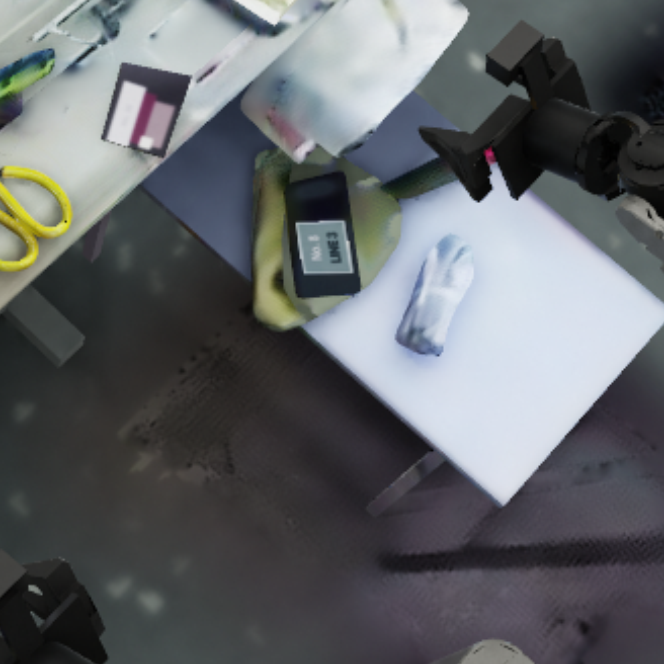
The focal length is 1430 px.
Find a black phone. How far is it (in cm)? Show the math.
Pixel: (312, 239)
Edge pixels: (312, 178), (329, 295)
Apparent size = √((329 − 312)² + (295 − 178)²) = 118 px
Actual size ≈ 14.2 cm
Distance from the camera = focal length × actual size / apparent size = 1430 × 14.2 / 118 = 172.1 cm
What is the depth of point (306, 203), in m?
1.663
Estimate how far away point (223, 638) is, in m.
1.965
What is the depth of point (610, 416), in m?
2.227
